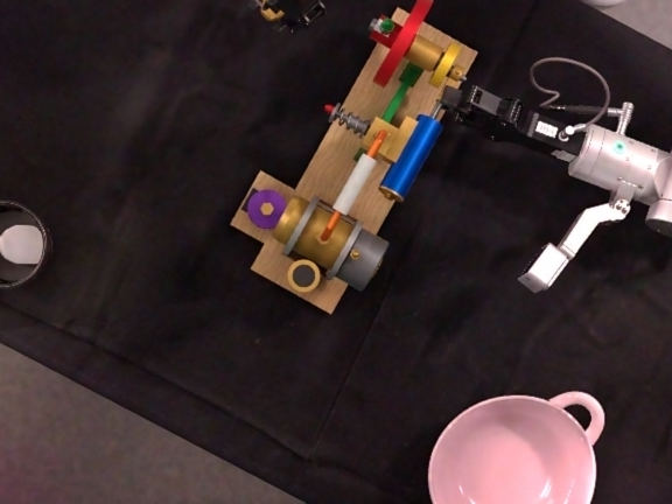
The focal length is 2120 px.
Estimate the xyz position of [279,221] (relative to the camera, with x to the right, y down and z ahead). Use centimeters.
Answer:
(-5.6, -3.0, 208.5)

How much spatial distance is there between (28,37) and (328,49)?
1.022 feet

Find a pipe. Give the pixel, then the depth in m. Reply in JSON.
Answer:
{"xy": [365, 161], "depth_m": 2.036}

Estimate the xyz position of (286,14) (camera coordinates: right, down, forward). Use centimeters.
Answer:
(-4.9, -23.7, 211.7)

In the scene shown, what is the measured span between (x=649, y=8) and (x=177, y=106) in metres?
0.994

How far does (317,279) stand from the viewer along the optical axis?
201.3 cm

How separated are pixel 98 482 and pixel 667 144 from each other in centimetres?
107.1

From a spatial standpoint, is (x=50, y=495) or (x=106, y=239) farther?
(x=50, y=495)

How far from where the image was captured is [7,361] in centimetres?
293.5

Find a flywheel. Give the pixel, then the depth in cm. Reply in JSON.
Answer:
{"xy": [393, 42], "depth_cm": 210.7}

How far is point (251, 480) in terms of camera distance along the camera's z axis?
2.946m

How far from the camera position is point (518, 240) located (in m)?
2.221

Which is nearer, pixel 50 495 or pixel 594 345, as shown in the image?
pixel 594 345

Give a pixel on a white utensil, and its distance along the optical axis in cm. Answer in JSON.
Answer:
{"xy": [23, 238], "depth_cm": 216.1}

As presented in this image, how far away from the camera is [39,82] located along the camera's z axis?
2204 millimetres

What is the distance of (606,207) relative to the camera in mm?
2118

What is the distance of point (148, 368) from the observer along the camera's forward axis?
2203mm

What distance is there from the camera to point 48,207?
2202mm

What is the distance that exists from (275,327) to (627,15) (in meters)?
0.986

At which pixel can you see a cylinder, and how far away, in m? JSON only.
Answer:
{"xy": [408, 161], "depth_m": 2.101}
